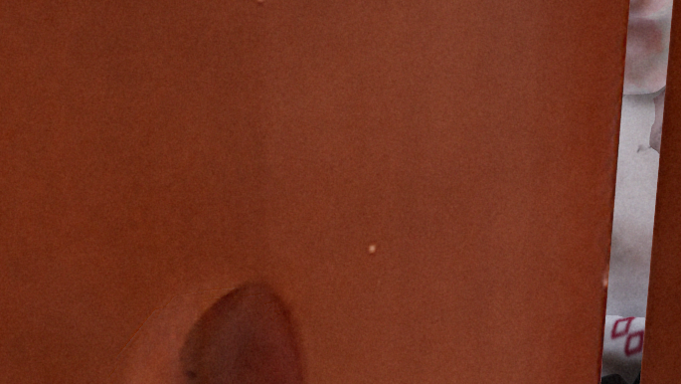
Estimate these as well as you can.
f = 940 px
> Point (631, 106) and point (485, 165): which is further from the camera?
point (631, 106)
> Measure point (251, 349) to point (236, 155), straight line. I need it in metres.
0.04
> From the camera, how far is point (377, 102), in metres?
0.16
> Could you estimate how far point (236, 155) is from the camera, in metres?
0.15
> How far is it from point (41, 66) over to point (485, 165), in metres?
0.08
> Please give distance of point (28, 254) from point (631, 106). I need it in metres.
0.21
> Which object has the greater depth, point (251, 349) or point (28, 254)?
point (251, 349)
